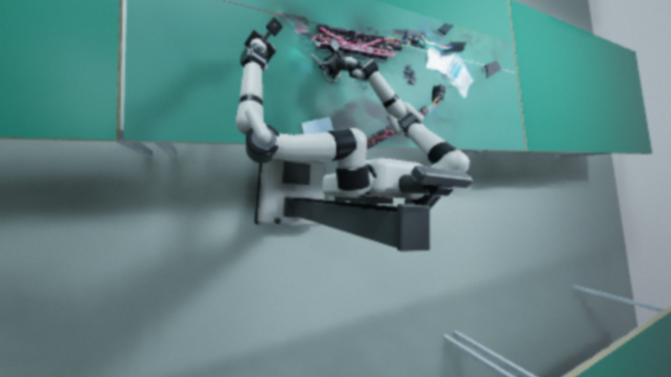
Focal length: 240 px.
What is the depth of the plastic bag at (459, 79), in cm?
153.3
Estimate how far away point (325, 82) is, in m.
1.134
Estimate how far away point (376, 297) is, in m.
2.008
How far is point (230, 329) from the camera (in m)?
1.570
